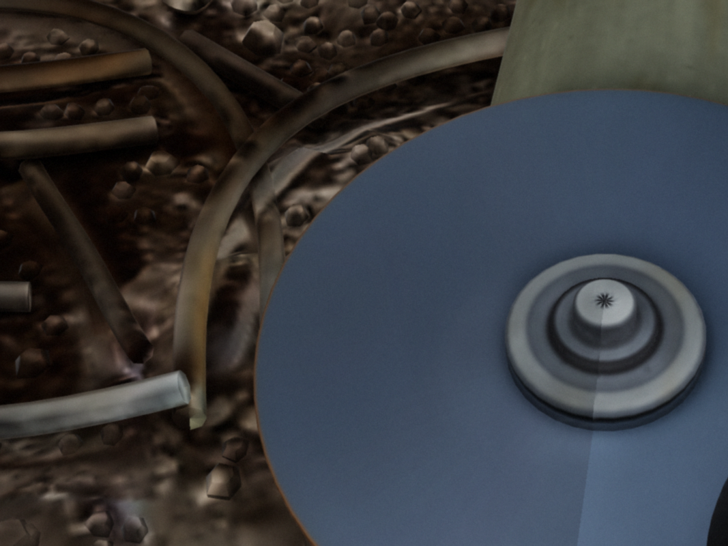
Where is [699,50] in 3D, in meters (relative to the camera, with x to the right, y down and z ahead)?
(0.070, -0.046, 0.367)

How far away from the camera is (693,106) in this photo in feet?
1.10

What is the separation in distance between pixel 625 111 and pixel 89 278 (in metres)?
0.16

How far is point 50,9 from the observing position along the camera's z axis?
519 mm

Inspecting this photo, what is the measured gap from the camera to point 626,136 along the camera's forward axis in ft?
1.09

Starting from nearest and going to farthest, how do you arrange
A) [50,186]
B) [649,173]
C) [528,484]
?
1. [528,484]
2. [649,173]
3. [50,186]

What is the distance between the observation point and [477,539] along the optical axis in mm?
283

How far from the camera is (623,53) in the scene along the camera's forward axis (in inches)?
14.49

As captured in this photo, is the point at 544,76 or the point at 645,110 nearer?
the point at 645,110

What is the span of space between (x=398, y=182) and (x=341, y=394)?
48mm

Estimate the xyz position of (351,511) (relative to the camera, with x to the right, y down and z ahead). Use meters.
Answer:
(-0.002, 0.039, 0.289)

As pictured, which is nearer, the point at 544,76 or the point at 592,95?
the point at 592,95

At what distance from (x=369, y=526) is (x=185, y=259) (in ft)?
0.49

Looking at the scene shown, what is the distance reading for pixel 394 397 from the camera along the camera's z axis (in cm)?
30.2

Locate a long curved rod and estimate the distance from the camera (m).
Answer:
(185, 321), 0.405 m

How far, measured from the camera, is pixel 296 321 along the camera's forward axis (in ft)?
1.03

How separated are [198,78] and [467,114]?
0.16 meters

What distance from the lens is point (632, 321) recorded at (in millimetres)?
292
